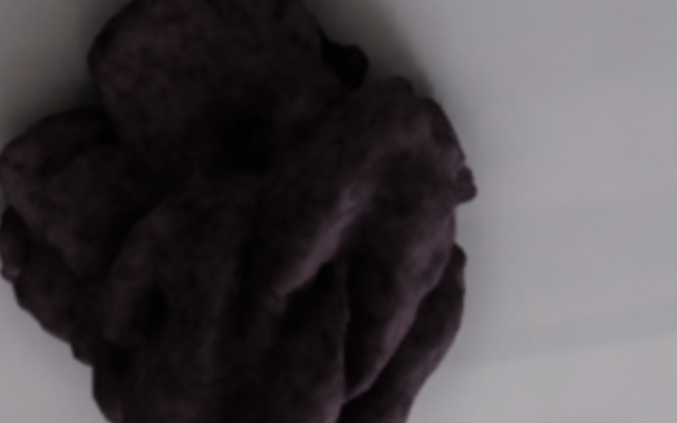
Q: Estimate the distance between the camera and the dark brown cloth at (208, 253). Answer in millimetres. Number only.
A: 141
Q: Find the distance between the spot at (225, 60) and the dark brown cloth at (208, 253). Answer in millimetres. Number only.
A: 33
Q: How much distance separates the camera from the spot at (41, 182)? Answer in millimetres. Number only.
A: 156
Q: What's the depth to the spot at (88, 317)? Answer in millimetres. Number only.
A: 161
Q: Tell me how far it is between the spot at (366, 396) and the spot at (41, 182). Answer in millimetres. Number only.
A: 68
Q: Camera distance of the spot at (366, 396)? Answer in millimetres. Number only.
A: 155
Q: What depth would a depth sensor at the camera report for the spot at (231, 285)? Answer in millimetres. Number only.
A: 141
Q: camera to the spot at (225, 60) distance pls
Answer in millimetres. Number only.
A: 150
